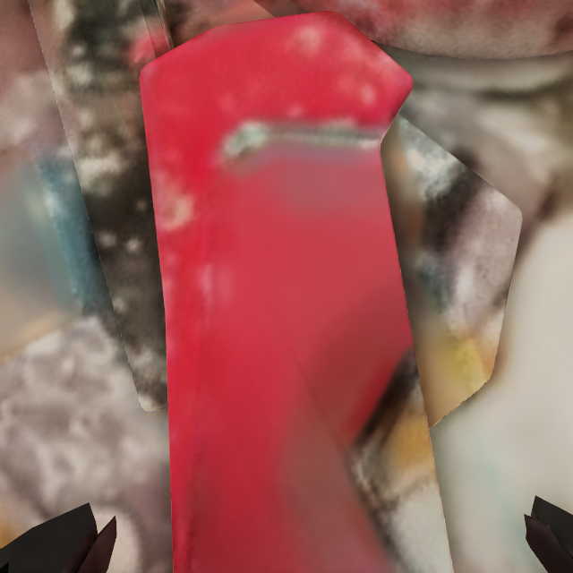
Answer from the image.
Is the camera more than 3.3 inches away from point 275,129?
Yes.
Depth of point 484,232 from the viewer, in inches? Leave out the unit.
5.2
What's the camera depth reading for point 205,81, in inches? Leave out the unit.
5.0
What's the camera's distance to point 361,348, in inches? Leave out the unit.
4.8
